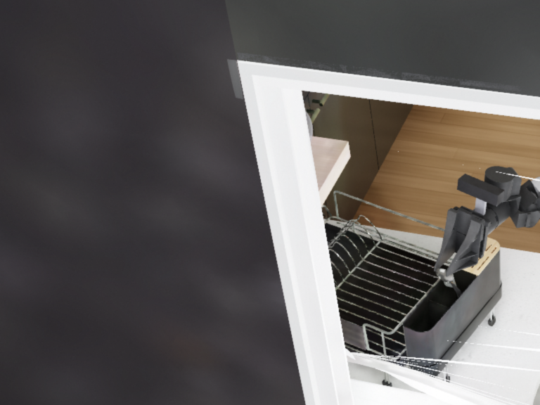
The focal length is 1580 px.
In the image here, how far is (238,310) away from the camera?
8.950 ft

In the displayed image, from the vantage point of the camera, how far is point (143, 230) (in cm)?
268.7

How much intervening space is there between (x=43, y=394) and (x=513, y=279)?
103.9 cm

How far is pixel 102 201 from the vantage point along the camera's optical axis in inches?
105.43

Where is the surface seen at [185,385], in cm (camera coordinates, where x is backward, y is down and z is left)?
(-293.4, 34.0, 15.7)

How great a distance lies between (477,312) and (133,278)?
80.2 cm

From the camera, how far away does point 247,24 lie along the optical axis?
228.8 cm

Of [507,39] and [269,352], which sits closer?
[507,39]

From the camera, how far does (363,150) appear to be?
15.970 ft

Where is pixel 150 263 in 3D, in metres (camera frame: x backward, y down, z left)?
(-2.736, 0.105, 0.206)

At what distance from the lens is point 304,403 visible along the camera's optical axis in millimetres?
2829

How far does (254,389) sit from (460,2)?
1000 millimetres

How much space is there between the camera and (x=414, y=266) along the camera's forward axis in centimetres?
342.5

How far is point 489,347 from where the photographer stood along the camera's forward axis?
327.8 cm

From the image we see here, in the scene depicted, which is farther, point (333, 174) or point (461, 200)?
point (461, 200)

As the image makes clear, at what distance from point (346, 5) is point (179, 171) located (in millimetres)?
493

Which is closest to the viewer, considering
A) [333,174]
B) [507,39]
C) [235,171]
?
[507,39]

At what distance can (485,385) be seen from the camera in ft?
10.501

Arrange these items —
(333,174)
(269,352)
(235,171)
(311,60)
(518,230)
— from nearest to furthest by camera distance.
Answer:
(311,60), (235,171), (269,352), (333,174), (518,230)

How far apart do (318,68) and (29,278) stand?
2.840 feet

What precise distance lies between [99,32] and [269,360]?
0.701m

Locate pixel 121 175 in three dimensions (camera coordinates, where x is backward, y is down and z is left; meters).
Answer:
(-2.614, -0.045, 0.245)

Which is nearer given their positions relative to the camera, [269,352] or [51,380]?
[269,352]
